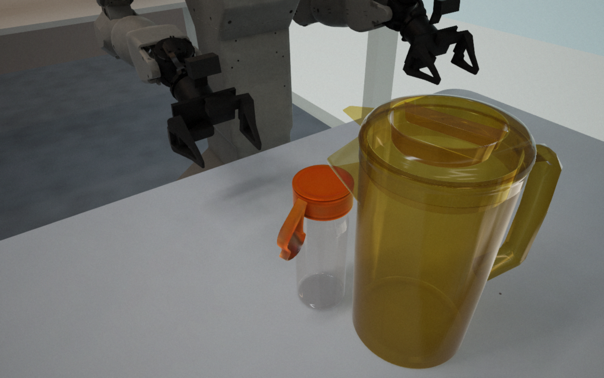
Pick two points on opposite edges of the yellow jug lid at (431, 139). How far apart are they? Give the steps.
True size ≈ 14.3 cm
Edges: (358, 133), (536, 149)
Size in the image = √((536 − 358)² + (149 − 133)²) = 179 px
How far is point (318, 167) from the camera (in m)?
0.471
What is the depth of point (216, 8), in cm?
84.0
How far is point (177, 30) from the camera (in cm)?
73.7
